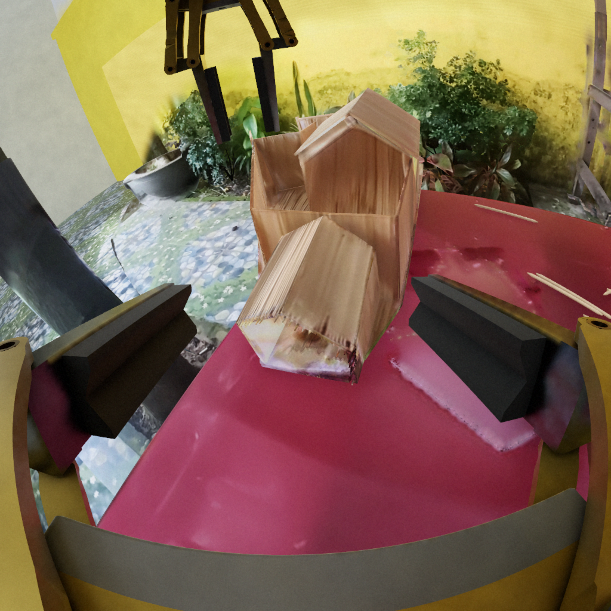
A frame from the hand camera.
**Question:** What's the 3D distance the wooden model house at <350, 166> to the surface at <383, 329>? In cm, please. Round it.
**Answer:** approx. 13 cm

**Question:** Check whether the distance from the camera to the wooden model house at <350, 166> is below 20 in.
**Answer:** yes

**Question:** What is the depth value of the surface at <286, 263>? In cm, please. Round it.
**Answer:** approx. 15 cm

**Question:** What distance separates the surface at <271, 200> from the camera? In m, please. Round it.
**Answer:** approx. 0.32 m

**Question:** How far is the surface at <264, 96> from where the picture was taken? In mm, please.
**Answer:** approx. 209 mm

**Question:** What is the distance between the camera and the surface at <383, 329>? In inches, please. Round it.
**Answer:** approx. 7 in

